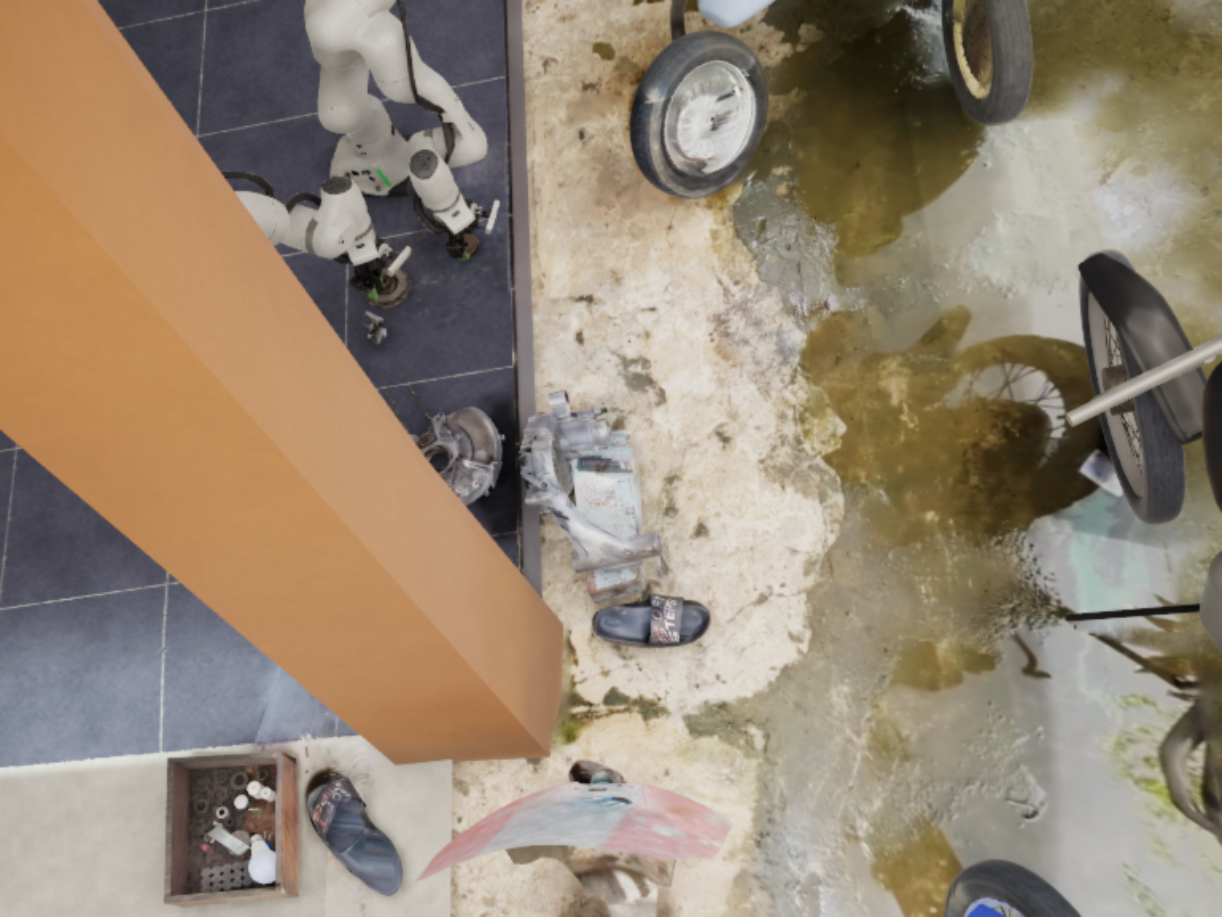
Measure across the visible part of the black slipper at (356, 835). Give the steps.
Real size ≈ 10.4 cm
Endpoints: (332, 853), (374, 824)
Apparent size = √((374 − 332)² + (853 − 824)²) = 51 px
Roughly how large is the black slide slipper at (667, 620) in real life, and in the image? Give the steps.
Real size ≈ 27.0 cm
Endpoints: (591, 620), (711, 620)
Apparent size = 711 − 591 = 120 px
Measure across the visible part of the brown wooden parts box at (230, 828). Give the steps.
Real size ≈ 30.9 cm
Endpoints: (229, 754), (231, 902)
Apparent size = √((231 − 229)² + (902 − 754)²) = 148 px
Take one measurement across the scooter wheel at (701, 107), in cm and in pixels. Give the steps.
Real size ≈ 39.8 cm
Endpoints: (667, 194), (730, 35)
Apparent size = √((730 − 667)² + (194 − 35)²) = 171 px
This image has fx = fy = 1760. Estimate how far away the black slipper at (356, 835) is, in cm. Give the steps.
Depth = focal length × real size ÷ apparent size = 1760 × 10.4 ÷ 51 = 358.9 cm
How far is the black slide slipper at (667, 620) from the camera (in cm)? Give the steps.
Depth = focal length × real size ÷ apparent size = 1760 × 27.0 ÷ 120 = 396.0 cm
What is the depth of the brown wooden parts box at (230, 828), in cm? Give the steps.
Depth = focal length × real size ÷ apparent size = 1760 × 30.9 ÷ 148 = 367.5 cm
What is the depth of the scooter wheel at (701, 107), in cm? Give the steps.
Depth = focal length × real size ÷ apparent size = 1760 × 39.8 ÷ 171 = 409.6 cm
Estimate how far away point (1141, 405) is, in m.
3.325
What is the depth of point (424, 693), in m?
3.335
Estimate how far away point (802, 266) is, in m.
4.220
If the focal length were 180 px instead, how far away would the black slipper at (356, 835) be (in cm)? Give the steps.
Depth = focal length × real size ÷ apparent size = 180 × 10.4 ÷ 51 = 36.7 cm
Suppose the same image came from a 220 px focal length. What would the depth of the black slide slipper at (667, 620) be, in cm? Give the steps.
Depth = focal length × real size ÷ apparent size = 220 × 27.0 ÷ 120 = 49.5 cm
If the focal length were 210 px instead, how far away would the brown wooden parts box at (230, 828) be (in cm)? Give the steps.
Depth = focal length × real size ÷ apparent size = 210 × 30.9 ÷ 148 = 43.8 cm
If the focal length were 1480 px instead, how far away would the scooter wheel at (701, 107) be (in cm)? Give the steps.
Depth = focal length × real size ÷ apparent size = 1480 × 39.8 ÷ 171 = 344.5 cm
